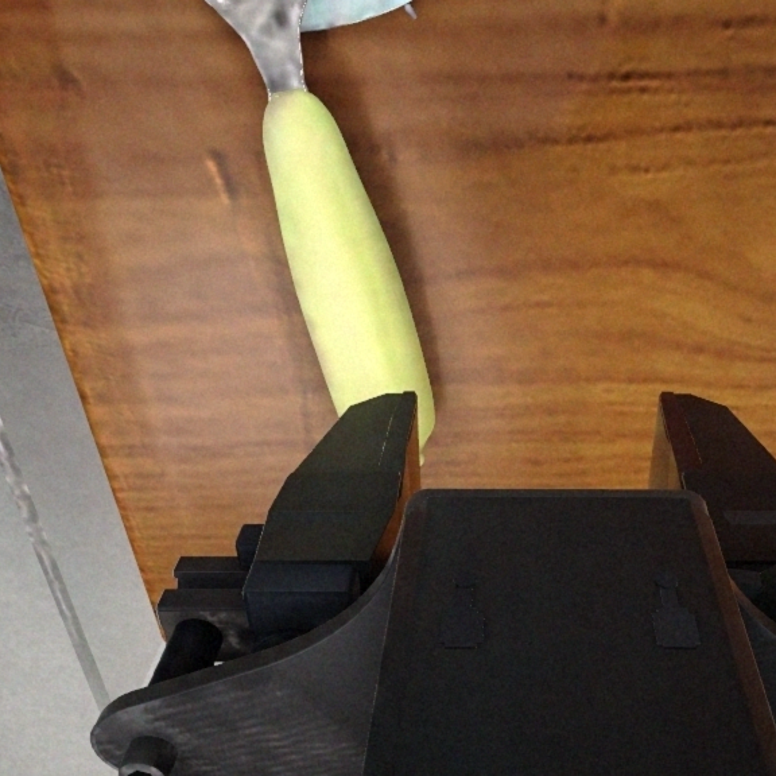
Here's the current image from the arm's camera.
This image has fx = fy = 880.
- gripper has to go left to reach the green-handled spoon @ (x=385, y=349)? Yes or no?
- yes
- offset fingertips→the spot at pixel (x=328, y=222), gripper frame, all three axes
- left: 4.1 centimeters, then up: 2.5 centimeters, then forward: 4.0 centimeters
- left/right + up/down from the gripper's centerline to the spot at pixel (x=241, y=22)
- left: 5.5 centimeters, then up: 6.1 centimeters
- Next target the spot at pixel (x=293, y=232): what gripper-frame move gets the fingertips there?
- left: 4.9 centimeters, then up: 2.2 centimeters, then forward: 4.0 centimeters
- What is the depth gap between the gripper fingertips and the green-handled spoon @ (x=385, y=349), along the approach direction only?
- 4.1 centimeters
